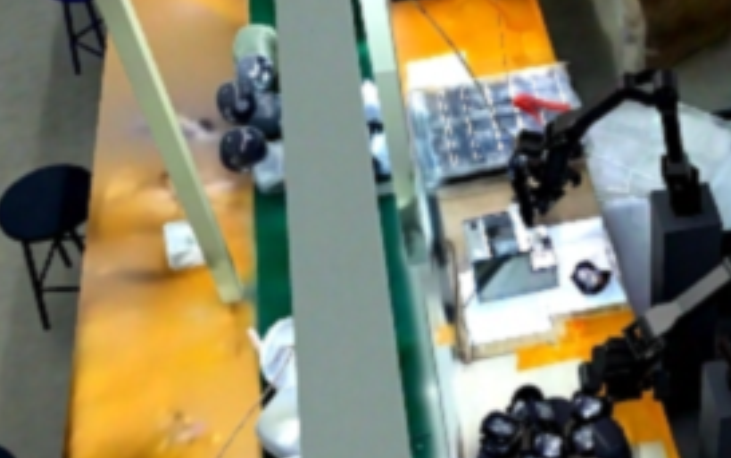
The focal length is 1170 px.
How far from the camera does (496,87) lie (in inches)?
119.96

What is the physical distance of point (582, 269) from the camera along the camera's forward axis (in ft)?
8.55

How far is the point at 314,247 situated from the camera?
1290mm

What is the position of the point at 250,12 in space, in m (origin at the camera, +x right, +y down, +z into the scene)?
(-0.343, -0.651, 3.571)

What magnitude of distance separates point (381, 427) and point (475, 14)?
2.41 meters

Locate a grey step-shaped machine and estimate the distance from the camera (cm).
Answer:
(496,239), 258.1 cm

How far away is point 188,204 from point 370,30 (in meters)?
0.59

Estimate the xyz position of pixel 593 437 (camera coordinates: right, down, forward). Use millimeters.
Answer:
(444, 408, 2266)

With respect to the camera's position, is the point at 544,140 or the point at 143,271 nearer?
the point at 544,140

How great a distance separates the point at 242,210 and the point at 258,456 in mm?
735

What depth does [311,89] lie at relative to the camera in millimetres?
1476

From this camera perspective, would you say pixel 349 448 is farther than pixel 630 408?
No

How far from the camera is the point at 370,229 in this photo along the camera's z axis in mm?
1294

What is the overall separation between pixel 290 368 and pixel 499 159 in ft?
2.44

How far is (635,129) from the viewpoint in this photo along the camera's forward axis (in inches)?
130.88

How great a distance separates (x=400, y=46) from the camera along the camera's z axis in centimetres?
332.0

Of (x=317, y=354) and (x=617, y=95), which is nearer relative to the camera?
(x=317, y=354)

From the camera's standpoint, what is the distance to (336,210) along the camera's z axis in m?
1.32
